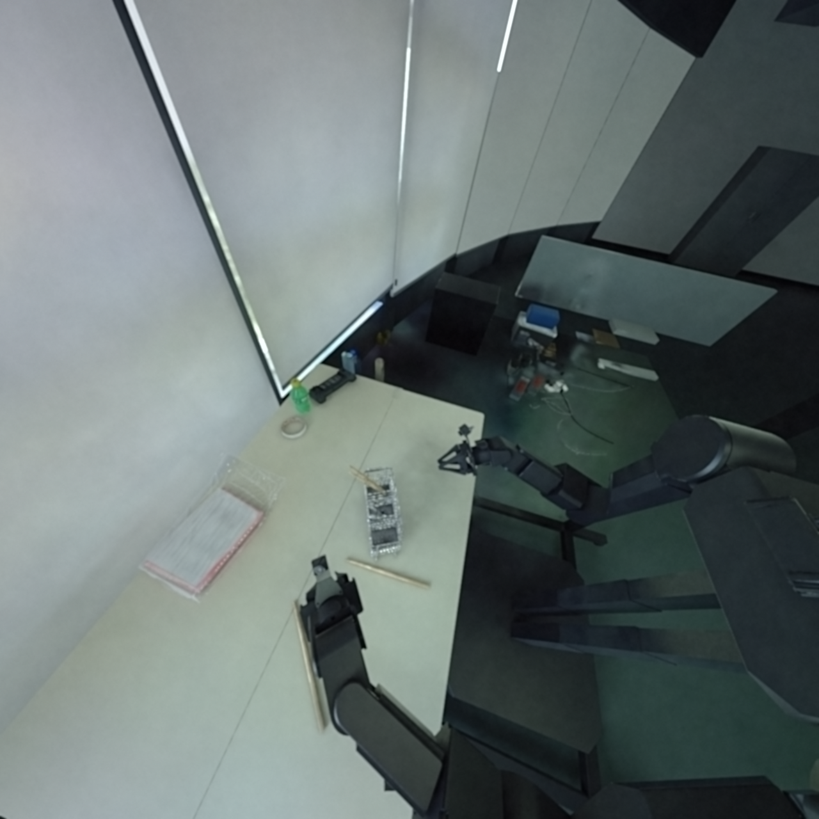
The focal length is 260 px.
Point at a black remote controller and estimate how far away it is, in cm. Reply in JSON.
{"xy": [317, 393], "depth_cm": 103.8}
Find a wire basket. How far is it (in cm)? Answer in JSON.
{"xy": [379, 537], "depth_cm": 73.9}
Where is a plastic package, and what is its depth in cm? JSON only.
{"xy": [175, 555], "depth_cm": 65.2}
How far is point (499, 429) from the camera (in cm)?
206.8
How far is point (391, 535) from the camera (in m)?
0.746
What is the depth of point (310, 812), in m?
0.461
